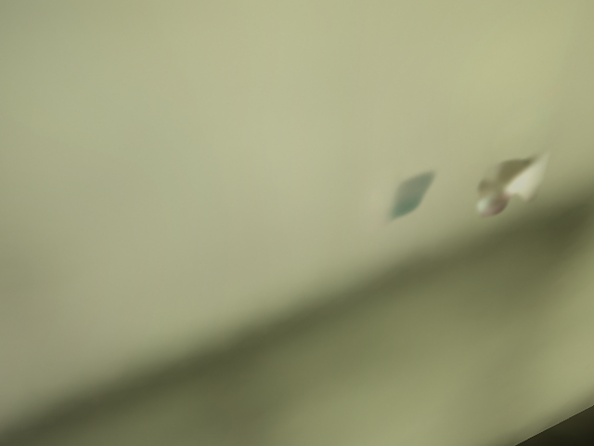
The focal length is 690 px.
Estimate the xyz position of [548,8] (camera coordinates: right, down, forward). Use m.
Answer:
(0.219, -0.186, 0.602)

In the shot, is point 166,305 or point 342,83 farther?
point 166,305

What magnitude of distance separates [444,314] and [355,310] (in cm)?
15.6

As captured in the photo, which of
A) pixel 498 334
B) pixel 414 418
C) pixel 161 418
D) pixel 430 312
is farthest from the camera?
pixel 414 418

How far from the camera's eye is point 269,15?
48.5 centimetres

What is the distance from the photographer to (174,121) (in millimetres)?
509

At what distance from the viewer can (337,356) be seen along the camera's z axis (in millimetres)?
839

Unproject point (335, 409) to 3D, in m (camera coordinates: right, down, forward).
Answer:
(0.052, 0.250, 0.930)

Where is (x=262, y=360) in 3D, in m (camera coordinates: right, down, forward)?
(-0.039, 0.154, 0.774)

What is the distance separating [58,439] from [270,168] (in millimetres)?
367

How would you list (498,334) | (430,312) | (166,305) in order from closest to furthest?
(166,305) → (430,312) → (498,334)

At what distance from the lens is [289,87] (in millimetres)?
535

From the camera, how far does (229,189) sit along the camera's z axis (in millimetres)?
579

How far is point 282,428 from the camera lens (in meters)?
0.902

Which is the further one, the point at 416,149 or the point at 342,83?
the point at 416,149

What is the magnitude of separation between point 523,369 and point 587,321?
0.126m

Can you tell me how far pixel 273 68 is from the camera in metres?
0.517

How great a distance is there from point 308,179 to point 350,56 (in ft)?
0.397

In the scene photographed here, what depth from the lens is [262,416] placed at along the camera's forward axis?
857 millimetres

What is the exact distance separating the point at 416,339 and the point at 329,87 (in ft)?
1.481

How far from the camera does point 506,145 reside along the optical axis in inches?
27.78

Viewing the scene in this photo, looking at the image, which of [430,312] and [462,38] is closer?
[462,38]

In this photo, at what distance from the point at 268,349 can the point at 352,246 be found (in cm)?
15.7
